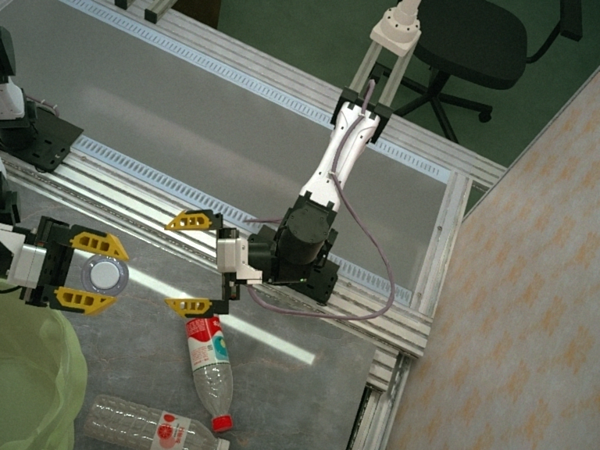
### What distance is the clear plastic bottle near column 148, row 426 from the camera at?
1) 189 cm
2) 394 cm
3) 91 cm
3) 91 cm

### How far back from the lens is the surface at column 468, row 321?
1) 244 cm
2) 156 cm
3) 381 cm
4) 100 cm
4) 100 cm

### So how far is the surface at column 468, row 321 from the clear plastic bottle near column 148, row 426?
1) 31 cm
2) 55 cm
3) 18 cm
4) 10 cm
2) 55 cm

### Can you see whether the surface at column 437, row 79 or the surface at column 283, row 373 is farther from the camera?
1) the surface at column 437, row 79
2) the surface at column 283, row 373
1) the surface at column 437, row 79

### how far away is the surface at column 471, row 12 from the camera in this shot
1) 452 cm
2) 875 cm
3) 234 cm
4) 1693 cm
3) 234 cm

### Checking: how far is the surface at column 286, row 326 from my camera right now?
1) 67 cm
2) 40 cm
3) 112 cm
3) 112 cm

